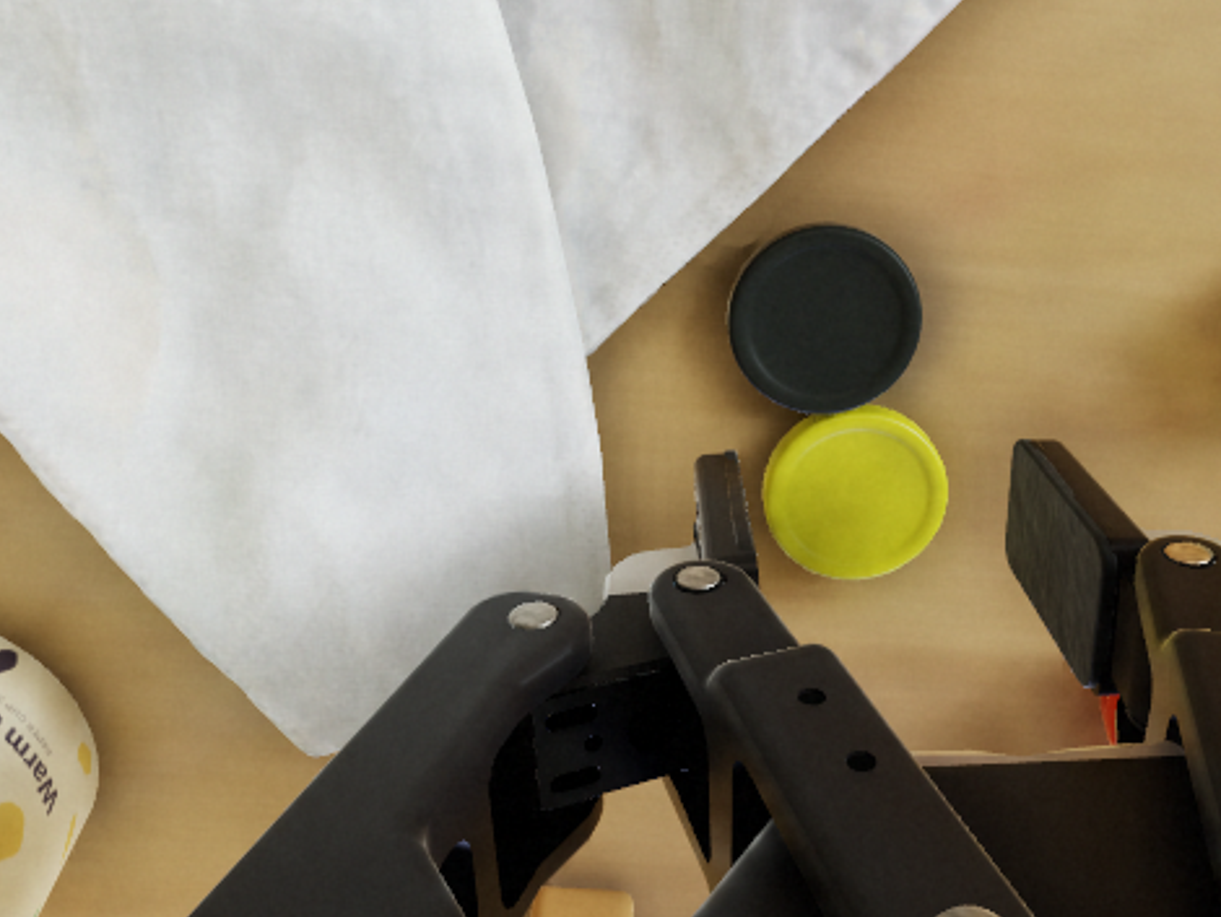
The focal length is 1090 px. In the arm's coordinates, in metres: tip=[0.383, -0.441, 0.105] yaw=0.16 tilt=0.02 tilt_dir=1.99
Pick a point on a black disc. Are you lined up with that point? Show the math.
Black disc: pixel (824, 287)
Where the gripper would land: (857, 461)
Offset right in the picture ≈ -0.006 m
Offset up in the picture ≈ 0.030 m
Picture right, in the arm's axes = (cos(yaw), sin(yaw)) = (cos(0.16), sin(0.16)) = (0.987, 0.159)
Picture up, in the arm's axes = (-sin(yaw), cos(yaw)) = (-0.159, 0.987)
Move = offset right × picture right + offset up × picture up = -0.006 × (0.987, 0.159) + 0.030 × (-0.159, 0.987) = (-0.011, 0.029) m
New position = tip + move = (0.383, -0.441) + (-0.011, 0.029) = (0.372, -0.412) m
Length of the move = √((-0.011)² + 0.029²) = 0.031 m
Lined up (within 0.02 m)? 0.031 ≥ 0.02, so no
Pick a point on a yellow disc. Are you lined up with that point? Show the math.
Yellow disc: pixel (853, 523)
Where the gripper would land: (857, 461)
Offset right in the picture ≈ 0.000 m
Offset up in the picture ≈ -0.012 m
Picture right, in the arm's axes = (cos(yaw), sin(yaw)) = (cos(0.16), sin(0.16)) = (0.987, 0.159)
Picture up, in the arm's axes = (-sin(yaw), cos(yaw)) = (-0.159, 0.987)
Move = offset right × picture right + offset up × picture up = 0.000 × (0.987, 0.159) + (-0.012) × (-0.159, 0.987) = (0.002, -0.012) m
New position = tip + move = (0.383, -0.441) + (0.002, -0.012) = (0.385, -0.453) m
Length of the move = √(0.002² + (-0.012)²) = 0.012 m
Lined up (within 0.02 m)? 0.012 < 0.02, so yes
